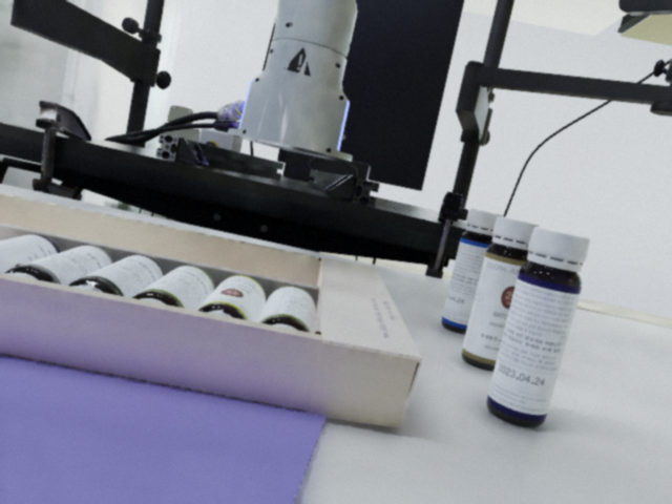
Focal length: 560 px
Tell me how far into the scene the white bottle near <530, 335> sits, measured from the camera. Answer: about 0.217 meters
Now determine: the point at <491, 290> or the point at <526, 482>, which is farther from the camera? Answer: the point at <491, 290>
Would the point at <218, 446> be more than 0.1 meters from the camera in this shot? Answer: yes
How far away from the viewer does the point at <276, 96> sit? Answer: about 0.769 meters
Distance from camera: which is greater, the point at <564, 319> or the point at <219, 356>? Answer: the point at <564, 319>
How far is the point at <379, 67> from where the picture was taken? Answer: about 1.925 meters
